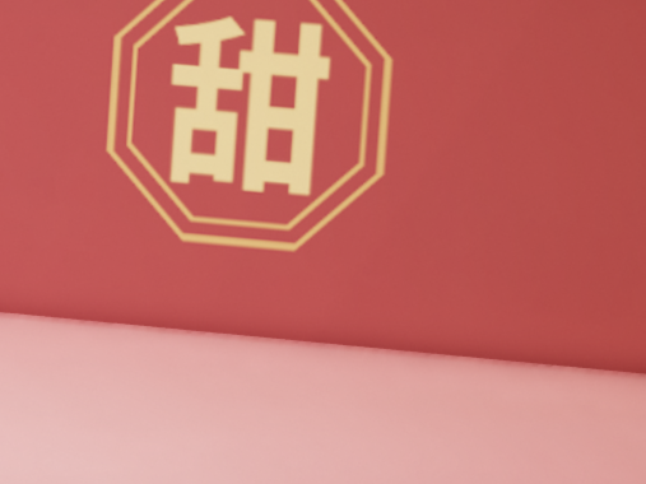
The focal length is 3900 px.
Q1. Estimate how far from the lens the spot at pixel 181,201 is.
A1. 44.9 cm

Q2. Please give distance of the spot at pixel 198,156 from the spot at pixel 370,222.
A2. 2.1 cm

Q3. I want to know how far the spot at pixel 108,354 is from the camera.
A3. 44.9 cm

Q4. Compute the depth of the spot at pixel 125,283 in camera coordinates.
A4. 45.1 cm

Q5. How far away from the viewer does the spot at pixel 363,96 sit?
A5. 44.4 cm

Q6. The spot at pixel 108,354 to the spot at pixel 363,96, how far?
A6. 4.2 cm

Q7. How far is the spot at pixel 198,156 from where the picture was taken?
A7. 44.8 cm

